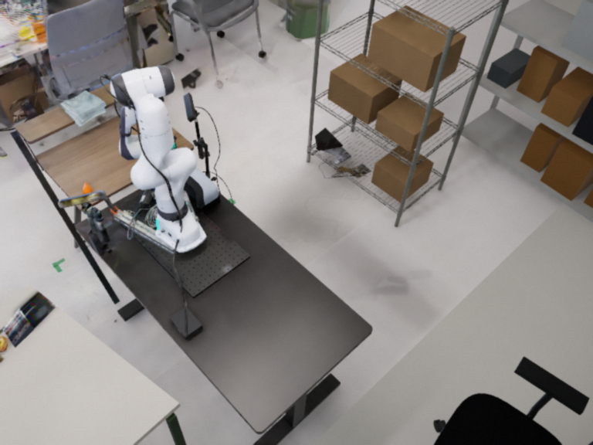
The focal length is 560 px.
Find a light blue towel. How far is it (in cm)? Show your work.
Position in the image: (89, 110)
Opposite edges: (69, 115), (100, 99)
Apparent size = sqrt((100 - 69)**2 + (115 - 99)**2) = 35 px
Physical size ~ 16.9 cm
Depth = focal length * physical size / apparent size = 560 * 16.9 / 35 = 270.4 cm
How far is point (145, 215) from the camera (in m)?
2.480
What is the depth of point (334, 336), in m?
2.160
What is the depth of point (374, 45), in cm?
286.0
